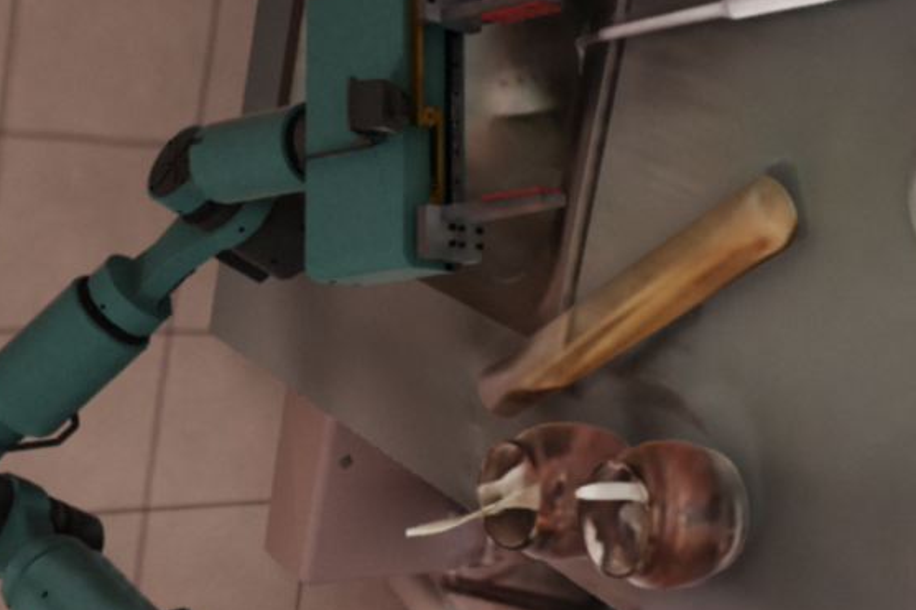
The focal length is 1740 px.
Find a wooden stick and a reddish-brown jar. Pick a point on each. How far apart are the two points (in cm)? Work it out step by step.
Wooden stick: pixel (719, 263), depth: about 97.5 cm
Reddish-brown jar: pixel (678, 526), depth: about 95.3 cm
Offset across the image: about 14.6 cm
Depth offset = 97.5 - 95.3 = 2.2 cm
Distance = sqrt(offset across the image^2 + depth offset^2) = sqrt(14.6^2 + 2.2^2) = 14.8 cm
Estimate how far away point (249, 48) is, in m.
1.44
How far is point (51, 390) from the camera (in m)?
1.04
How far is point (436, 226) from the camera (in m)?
0.86
